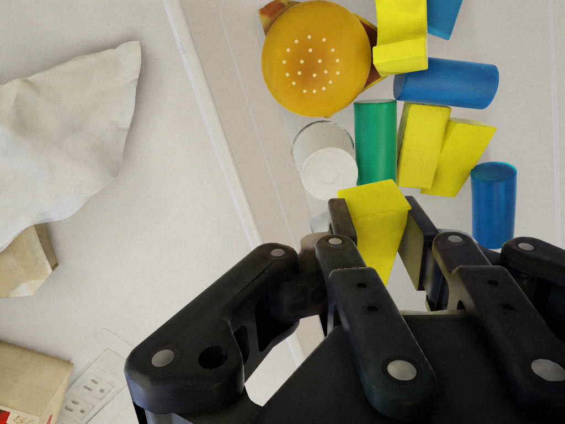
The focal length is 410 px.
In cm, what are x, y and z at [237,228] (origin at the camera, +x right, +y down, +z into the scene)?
(-3.8, 1.4, 34.3)

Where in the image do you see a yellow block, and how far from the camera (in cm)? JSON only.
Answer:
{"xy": [404, 37], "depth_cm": 24.9}

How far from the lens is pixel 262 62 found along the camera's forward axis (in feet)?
0.877

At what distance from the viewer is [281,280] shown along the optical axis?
115mm

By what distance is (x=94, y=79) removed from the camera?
0.272 meters

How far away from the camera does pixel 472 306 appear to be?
0.092 metres

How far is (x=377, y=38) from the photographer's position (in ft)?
0.847

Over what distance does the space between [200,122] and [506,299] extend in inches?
10.17

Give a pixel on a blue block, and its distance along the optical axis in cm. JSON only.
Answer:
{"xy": [494, 217], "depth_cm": 29.7}

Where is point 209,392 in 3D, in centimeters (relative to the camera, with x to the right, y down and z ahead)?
(-1.4, 3.4, 7.8)

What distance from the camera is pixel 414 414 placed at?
6.8 centimetres

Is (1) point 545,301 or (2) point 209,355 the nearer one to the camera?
(2) point 209,355

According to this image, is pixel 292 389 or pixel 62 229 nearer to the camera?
pixel 292 389

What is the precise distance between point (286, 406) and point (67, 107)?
259 millimetres

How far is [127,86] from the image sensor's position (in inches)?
10.96

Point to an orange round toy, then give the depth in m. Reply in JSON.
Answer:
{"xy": [324, 42], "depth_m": 0.253}

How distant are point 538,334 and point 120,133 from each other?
10.97 inches

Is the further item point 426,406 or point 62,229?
point 62,229

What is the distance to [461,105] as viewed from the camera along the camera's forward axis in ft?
0.907

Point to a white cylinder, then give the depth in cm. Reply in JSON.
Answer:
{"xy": [337, 164], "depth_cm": 26.4}

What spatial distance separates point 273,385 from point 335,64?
12.39 inches
